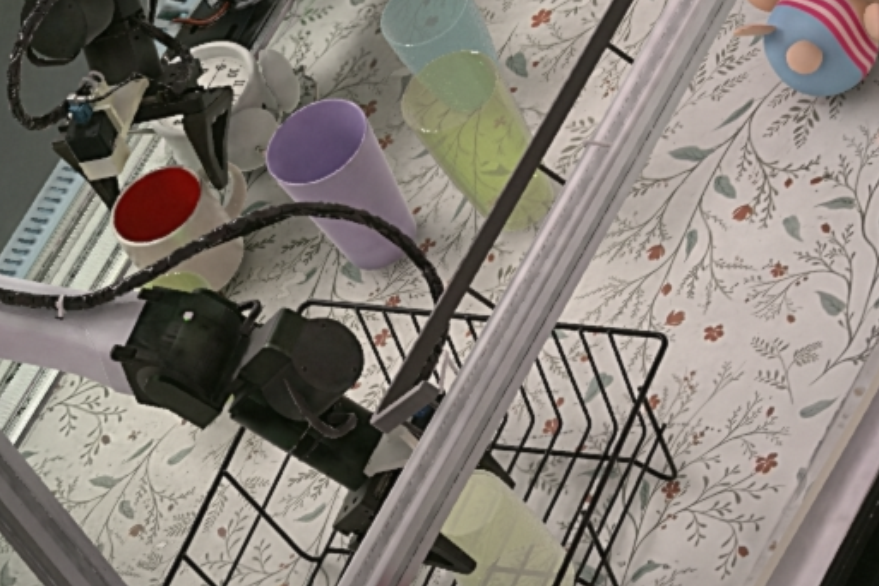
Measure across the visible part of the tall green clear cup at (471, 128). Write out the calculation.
Real span: about 7.8 cm
Endpoints: (433, 157), (513, 97)
Apparent span = sqrt((513 - 433)^2 + (157 - 97)^2) = 100 px
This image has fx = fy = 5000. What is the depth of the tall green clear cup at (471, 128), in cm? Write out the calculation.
Depth = focal length * real span / apparent span = 5000 * 7.8 / 100 = 390.0 cm
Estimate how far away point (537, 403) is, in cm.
386.0
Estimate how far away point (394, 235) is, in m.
3.576
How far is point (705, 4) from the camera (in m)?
3.427
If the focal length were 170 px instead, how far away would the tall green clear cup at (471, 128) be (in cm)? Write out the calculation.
Depth = focal length * real span / apparent span = 170 * 7.8 / 100 = 13.3 cm
